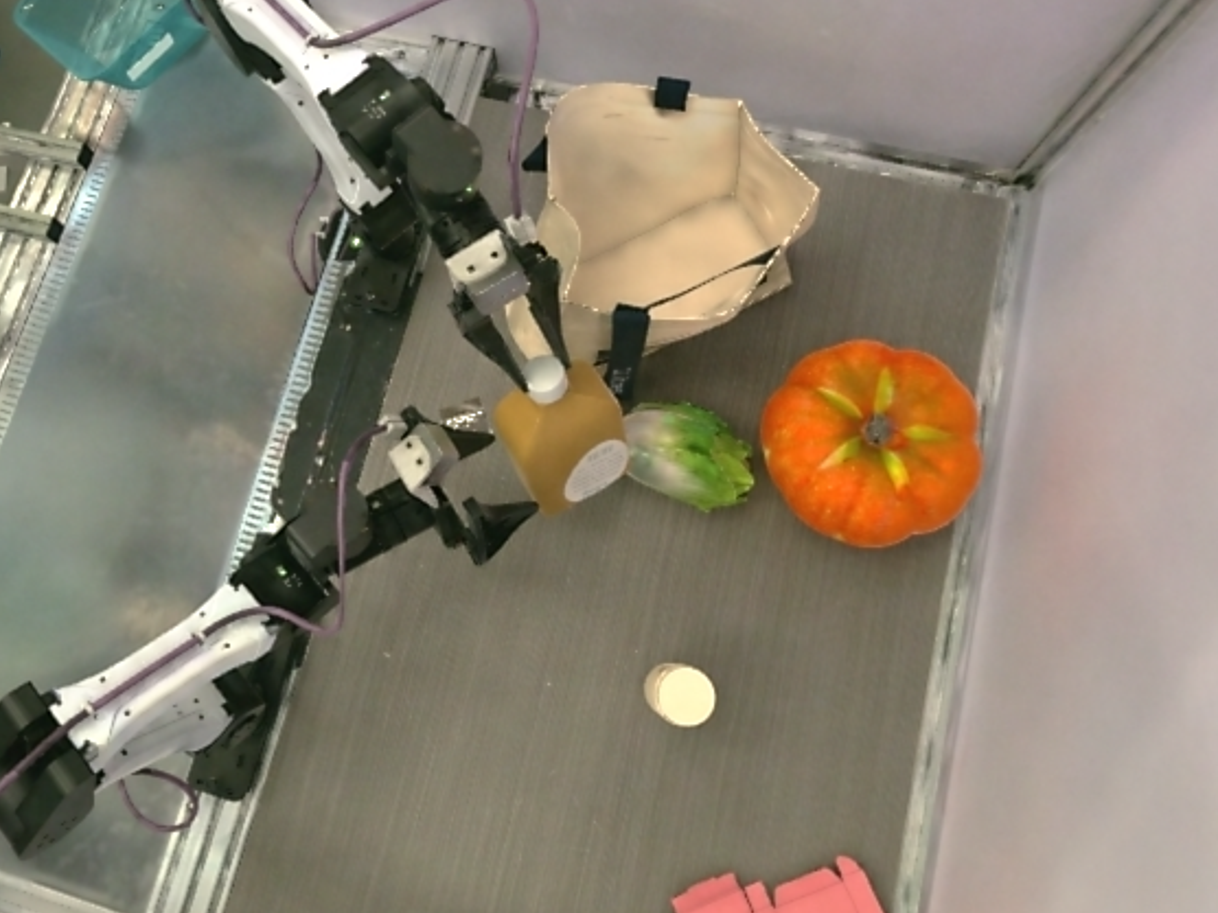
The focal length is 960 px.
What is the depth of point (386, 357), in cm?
124.4
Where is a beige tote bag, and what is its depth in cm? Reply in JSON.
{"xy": [702, 235], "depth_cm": 124.7}
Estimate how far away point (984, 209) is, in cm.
122.5
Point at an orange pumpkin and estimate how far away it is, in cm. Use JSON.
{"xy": [899, 458], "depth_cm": 102.4}
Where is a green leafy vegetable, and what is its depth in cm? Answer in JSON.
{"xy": [697, 465], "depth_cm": 107.8}
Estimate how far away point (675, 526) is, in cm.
115.8
